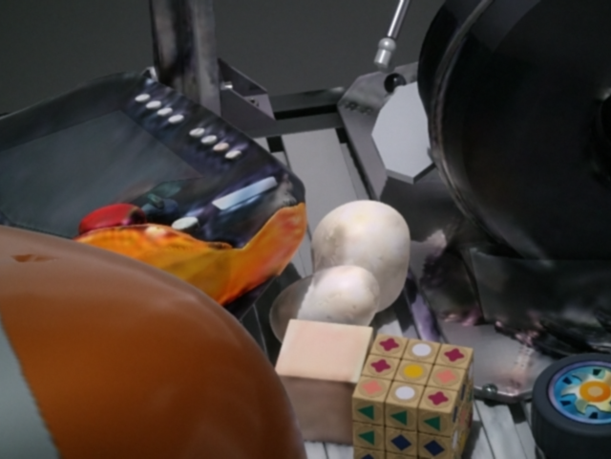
- the surface at (96, 126) depth: 5.6 feet
- dist the wooden puzzle cube at (419, 392) to the black round puck at (594, 422): 0.3 feet
- the wooden puzzle cube at (419, 392) z-depth: 4.9 feet
- the surface at (481, 207) / the surface at (9, 68) distance: 5.3 feet
- the surface at (489, 206) depth: 5.3 feet
- the black round puck at (594, 422) z-depth: 5.0 feet
- the surface at (9, 68) depth from viewpoint: 10.4 feet
- closer to camera (the surface at (158, 417) vs the surface at (454, 415)): The surface at (158, 417)
